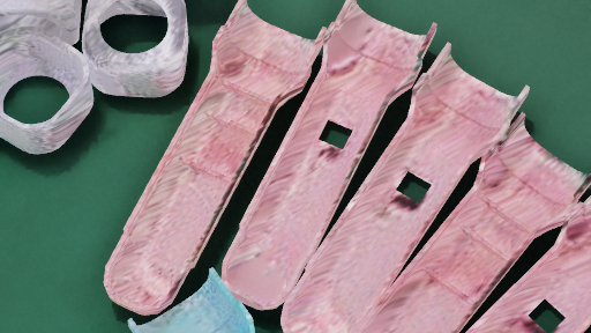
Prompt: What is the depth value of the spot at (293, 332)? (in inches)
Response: 16.8

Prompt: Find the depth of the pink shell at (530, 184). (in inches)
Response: 17.8

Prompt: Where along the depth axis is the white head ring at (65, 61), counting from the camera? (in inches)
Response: 18.2

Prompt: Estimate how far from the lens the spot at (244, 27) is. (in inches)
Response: 18.5

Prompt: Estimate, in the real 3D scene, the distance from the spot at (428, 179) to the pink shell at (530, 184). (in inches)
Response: 1.0

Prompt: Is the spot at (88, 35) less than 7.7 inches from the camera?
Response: No.

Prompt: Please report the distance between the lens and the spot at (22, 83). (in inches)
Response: 18.4

